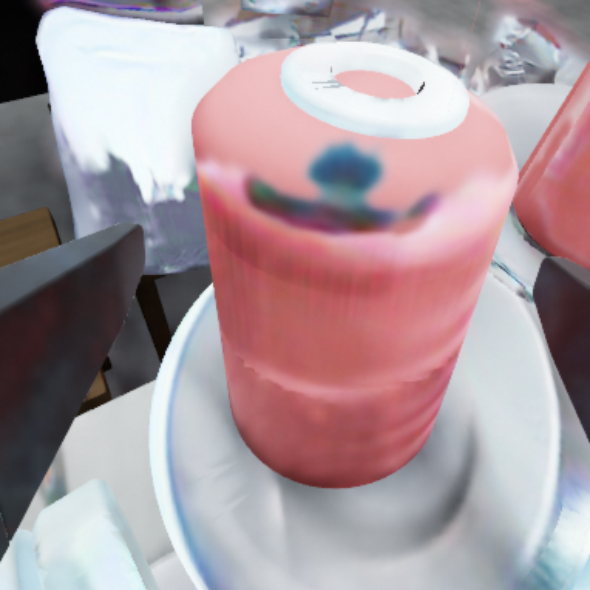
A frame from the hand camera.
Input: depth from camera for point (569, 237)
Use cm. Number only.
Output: 17.9
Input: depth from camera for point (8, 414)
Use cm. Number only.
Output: 7.6
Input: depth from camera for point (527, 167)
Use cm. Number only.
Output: 18.9
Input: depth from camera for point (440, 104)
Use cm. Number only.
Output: 7.3
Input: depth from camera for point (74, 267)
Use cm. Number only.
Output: 8.3
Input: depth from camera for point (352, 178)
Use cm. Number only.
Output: 7.2
